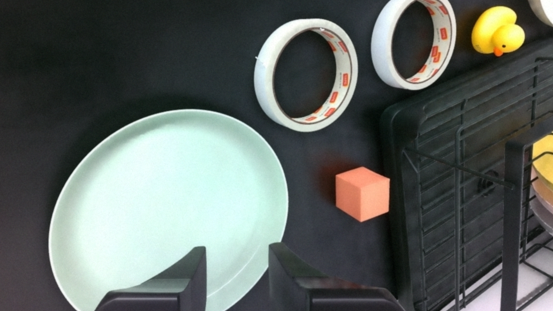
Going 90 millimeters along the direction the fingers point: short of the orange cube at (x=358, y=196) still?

yes

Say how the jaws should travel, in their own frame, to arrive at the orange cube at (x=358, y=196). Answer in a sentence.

Move the gripper 109 millimeters to the right, 24 millimeters down and 176 millimeters forward.

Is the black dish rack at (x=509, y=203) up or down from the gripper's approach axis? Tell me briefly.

Go down.

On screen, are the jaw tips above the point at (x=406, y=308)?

Yes.

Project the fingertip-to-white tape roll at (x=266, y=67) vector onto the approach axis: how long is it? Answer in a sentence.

Counting only the direction the gripper points, the white tape roll at (x=266, y=67) is ahead of the jaw tips by 135 millimeters.

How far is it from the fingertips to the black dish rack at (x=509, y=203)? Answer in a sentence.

Distance from the claw tips to the black dish rack is estimated at 239 millimeters.

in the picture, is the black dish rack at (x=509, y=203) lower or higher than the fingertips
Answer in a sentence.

In the picture, the black dish rack at (x=509, y=203) appears higher than the fingertips.

